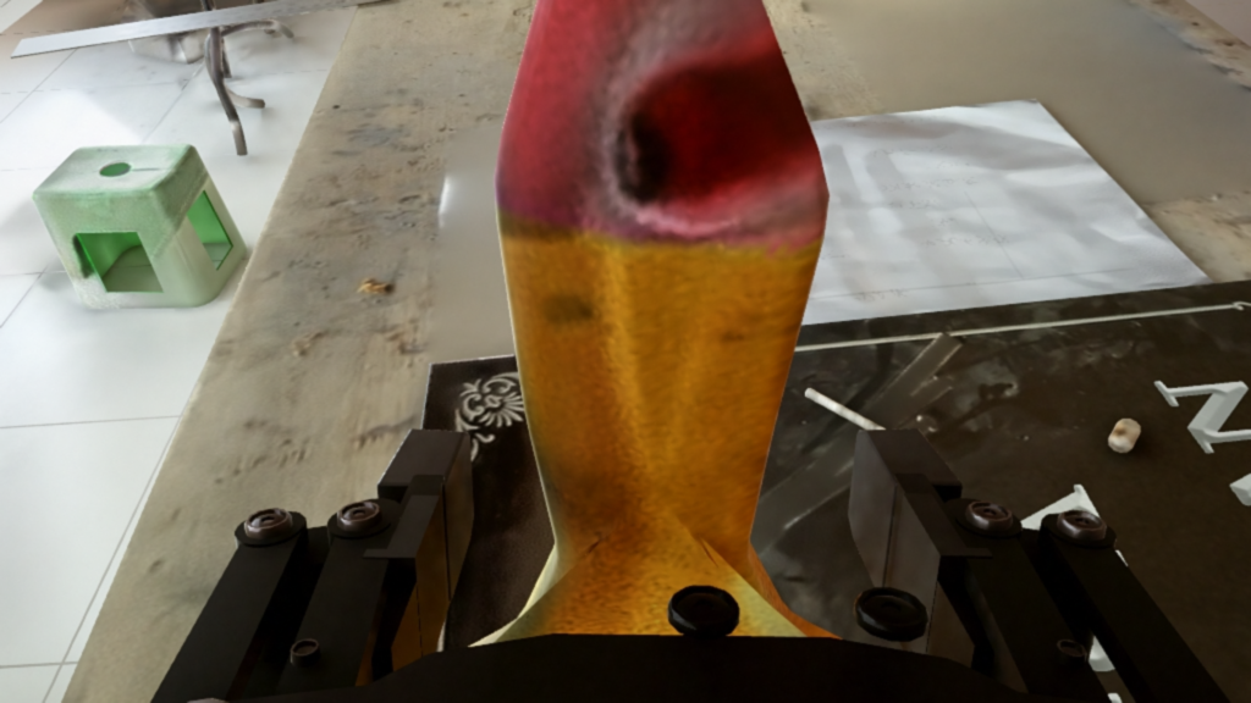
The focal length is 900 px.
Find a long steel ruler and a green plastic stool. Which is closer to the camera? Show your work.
Long steel ruler: pixel (161, 25), depth ≈ 73.7 cm
Green plastic stool: pixel (104, 195), depth ≈ 154.2 cm
Compare the depths: 73.7 < 154.2
Closer to the camera: long steel ruler
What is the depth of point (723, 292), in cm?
10.5
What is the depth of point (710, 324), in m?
0.108
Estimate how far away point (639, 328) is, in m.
0.108
